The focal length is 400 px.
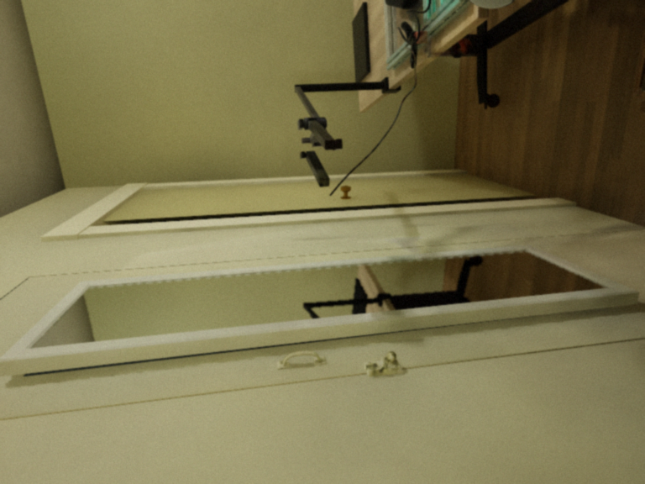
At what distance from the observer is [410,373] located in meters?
0.691

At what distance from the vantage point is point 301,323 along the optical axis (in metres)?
0.768

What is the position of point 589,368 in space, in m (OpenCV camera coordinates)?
(0.462, 0.219, 0.694)

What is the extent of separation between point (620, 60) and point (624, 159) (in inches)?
14.51

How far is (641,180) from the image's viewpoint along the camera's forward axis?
1.461 meters

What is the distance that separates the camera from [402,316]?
2.591 ft

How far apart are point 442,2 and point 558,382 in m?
1.021

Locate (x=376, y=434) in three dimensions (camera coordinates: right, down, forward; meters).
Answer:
(0.076, 0.270, 0.565)

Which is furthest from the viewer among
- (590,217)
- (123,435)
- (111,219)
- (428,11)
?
(111,219)

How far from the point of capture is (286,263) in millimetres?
1189

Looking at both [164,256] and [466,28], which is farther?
[164,256]

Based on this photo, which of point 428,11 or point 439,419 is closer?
point 439,419

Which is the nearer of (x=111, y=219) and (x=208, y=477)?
(x=208, y=477)

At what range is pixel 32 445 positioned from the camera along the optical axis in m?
0.557

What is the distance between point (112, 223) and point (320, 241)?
0.978 m

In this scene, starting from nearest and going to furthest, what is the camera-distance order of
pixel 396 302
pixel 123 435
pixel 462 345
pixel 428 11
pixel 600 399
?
pixel 123 435
pixel 600 399
pixel 462 345
pixel 396 302
pixel 428 11

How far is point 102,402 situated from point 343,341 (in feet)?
1.393

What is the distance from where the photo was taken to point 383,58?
1.761m

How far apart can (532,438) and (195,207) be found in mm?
1676

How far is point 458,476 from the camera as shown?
0.498m

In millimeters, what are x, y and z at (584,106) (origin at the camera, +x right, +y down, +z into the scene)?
(1097, -567, 1675)

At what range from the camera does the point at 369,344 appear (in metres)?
0.775

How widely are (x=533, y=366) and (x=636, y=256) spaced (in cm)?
76.0
